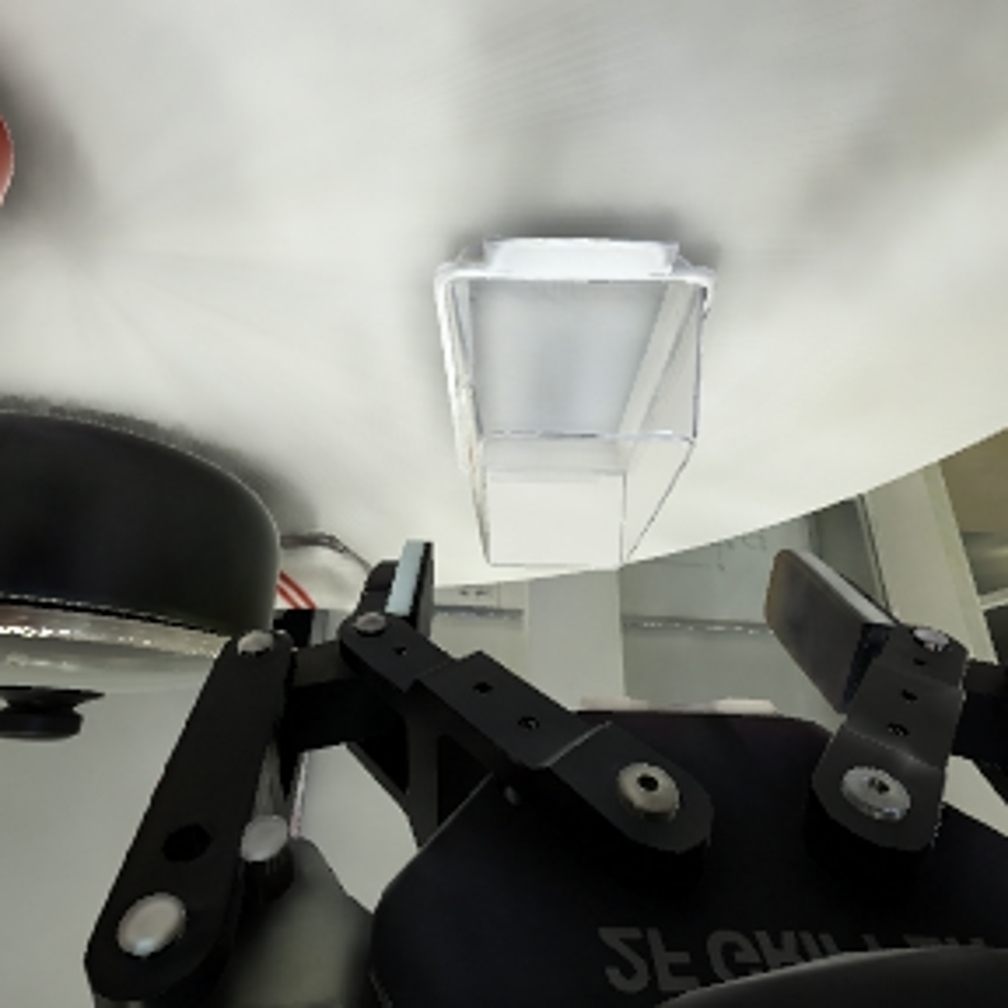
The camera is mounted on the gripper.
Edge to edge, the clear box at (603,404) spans 0.08 m.
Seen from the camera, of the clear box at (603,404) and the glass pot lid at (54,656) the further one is the glass pot lid.
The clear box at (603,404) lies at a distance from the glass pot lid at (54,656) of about 0.29 m.
